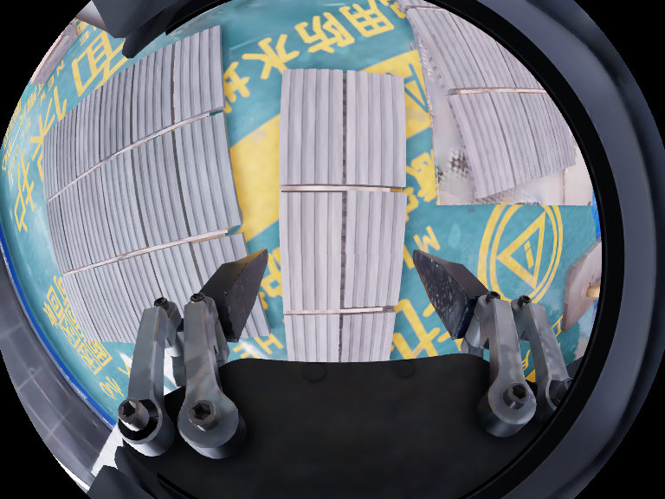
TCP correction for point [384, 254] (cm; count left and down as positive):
[-3.6, 2.2]
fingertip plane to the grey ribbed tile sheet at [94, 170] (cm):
5.2
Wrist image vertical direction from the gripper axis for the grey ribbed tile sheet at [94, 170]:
up
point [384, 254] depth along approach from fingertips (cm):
4.4
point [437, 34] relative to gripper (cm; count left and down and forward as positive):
[-9.3, -18.0, 7.9]
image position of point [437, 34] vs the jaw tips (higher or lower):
higher
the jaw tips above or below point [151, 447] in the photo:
above
